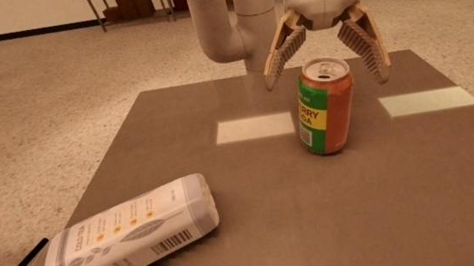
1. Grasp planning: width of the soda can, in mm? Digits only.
63
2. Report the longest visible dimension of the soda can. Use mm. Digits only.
129
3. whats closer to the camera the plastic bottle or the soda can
plastic bottle
